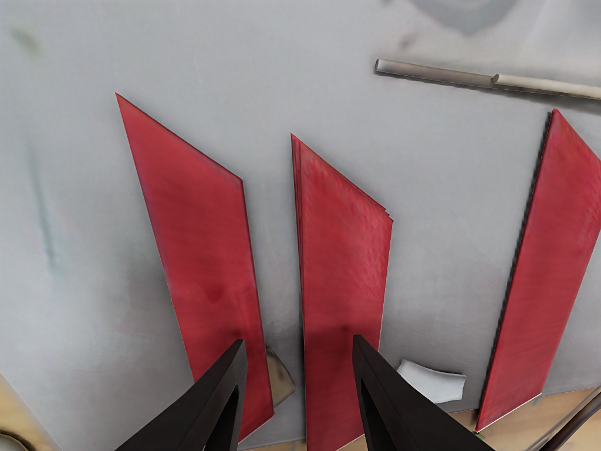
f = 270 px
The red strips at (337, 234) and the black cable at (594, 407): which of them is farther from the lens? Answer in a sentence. The black cable, it's more distant.
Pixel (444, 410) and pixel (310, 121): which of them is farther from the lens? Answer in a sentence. Pixel (444, 410), it's more distant.
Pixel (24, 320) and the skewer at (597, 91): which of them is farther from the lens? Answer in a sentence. Pixel (24, 320), it's more distant.
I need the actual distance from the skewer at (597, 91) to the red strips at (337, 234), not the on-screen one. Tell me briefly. Somewhere around 3.5 inches.
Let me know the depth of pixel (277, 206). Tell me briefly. Roughly 3.8 inches from the viewpoint.
